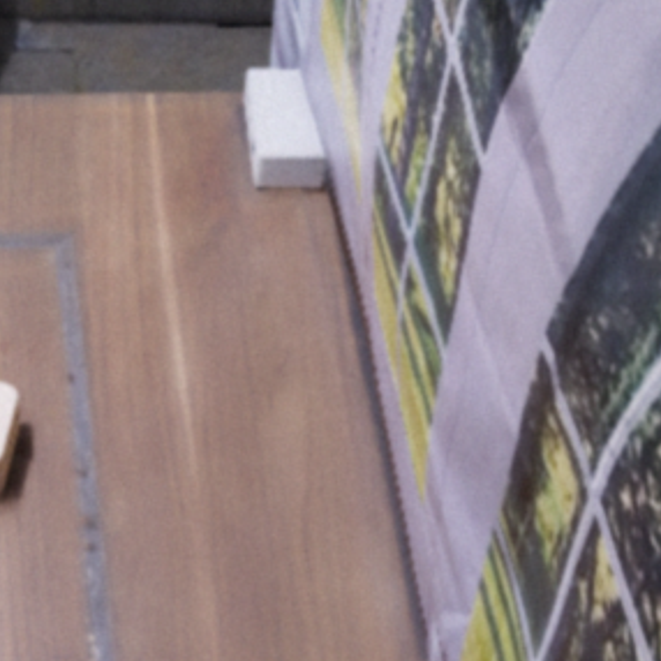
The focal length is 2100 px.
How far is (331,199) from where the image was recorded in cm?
212.8

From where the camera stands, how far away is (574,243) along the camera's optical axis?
1.247 meters

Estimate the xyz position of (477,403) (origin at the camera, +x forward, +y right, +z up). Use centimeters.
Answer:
(148.3, 10.4, -5.1)

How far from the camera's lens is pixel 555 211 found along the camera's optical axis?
50.23 inches

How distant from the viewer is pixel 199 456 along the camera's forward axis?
1.909 m

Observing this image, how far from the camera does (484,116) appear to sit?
1.407 metres

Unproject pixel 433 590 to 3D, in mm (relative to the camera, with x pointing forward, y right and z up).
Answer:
(1710, 84, -212)

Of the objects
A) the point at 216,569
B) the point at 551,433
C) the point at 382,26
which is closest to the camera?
the point at 551,433

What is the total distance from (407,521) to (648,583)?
2.223 feet

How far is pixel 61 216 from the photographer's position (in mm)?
2102

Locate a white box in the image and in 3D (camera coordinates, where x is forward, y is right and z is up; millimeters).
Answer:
(273, 123), at (2157, -58, 213)

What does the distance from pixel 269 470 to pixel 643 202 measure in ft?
2.647

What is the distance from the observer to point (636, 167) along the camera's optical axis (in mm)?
1168

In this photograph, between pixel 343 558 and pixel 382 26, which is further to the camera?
pixel 343 558

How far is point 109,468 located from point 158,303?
20.9cm

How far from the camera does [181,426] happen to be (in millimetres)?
1931

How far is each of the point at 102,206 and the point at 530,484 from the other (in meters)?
0.854
